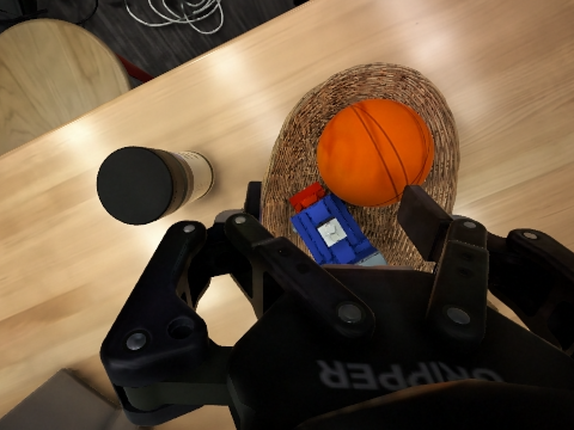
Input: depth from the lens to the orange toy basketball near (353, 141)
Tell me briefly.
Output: Somewhere near 21.4 centimetres.
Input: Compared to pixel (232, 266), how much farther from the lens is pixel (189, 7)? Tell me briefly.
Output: The gap is 105.9 centimetres.
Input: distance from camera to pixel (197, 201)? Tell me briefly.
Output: About 30.0 centimetres from the camera.
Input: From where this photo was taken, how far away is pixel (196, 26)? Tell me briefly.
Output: 118.7 centimetres or so.
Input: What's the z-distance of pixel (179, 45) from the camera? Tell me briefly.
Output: I'd estimate 119.7 centimetres.
